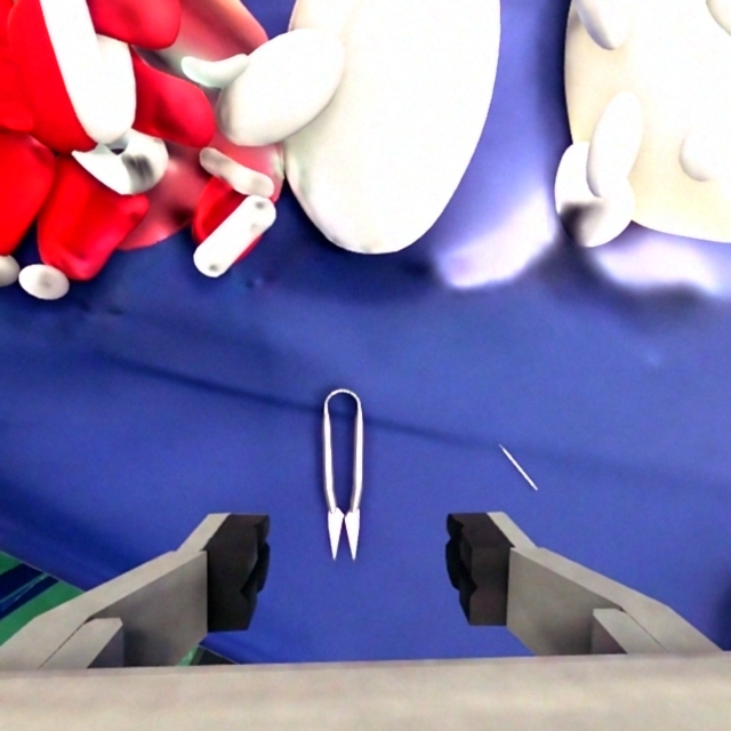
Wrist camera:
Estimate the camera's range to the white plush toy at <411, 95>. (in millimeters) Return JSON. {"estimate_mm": 110}
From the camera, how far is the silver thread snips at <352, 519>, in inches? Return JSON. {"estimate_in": 6.6}
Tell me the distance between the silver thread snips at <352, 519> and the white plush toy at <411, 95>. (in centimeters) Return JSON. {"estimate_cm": 19.4}
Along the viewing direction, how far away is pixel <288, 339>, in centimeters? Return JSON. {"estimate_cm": 16.7}
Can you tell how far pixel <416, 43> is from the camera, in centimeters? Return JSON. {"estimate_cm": 10.6}
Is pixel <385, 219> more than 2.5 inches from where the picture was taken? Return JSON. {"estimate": true}
